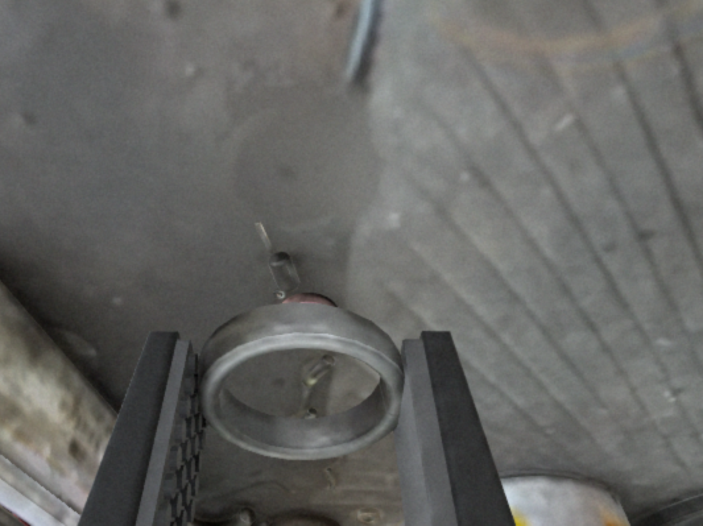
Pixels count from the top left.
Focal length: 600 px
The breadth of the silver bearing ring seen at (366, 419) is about 0.031 m.
